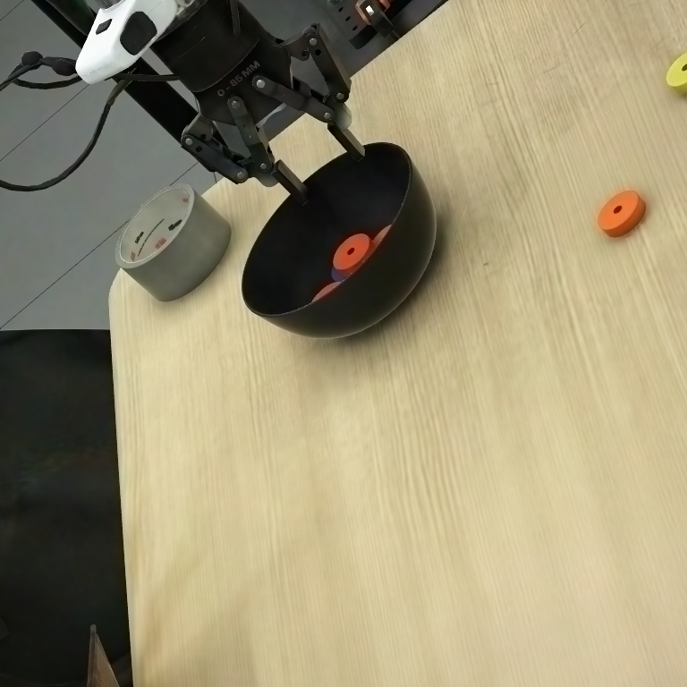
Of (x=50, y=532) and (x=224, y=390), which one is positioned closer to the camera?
(x=224, y=390)

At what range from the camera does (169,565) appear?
2094 mm

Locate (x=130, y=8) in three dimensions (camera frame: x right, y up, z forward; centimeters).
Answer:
(-15.6, 24.4, 200.1)

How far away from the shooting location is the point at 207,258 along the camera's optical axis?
7.689ft

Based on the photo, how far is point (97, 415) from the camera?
262.9 centimetres

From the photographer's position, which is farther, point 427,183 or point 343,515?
point 427,183

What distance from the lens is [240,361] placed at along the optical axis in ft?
7.28

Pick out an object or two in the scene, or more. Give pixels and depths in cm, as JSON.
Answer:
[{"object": "orange disc", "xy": [621, 220], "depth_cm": 195.5}]

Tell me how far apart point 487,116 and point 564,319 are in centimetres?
30.6

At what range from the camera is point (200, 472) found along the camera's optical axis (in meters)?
2.15

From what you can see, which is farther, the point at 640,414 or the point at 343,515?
the point at 343,515

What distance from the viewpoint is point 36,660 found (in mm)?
2550

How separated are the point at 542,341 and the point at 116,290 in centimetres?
61.3

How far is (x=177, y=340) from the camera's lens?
2.31 metres

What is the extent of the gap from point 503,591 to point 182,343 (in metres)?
0.59

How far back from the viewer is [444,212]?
2.15 metres

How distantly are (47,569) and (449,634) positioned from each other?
779mm

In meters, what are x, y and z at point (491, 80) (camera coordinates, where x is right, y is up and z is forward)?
(0.121, 0.214, 2.232)
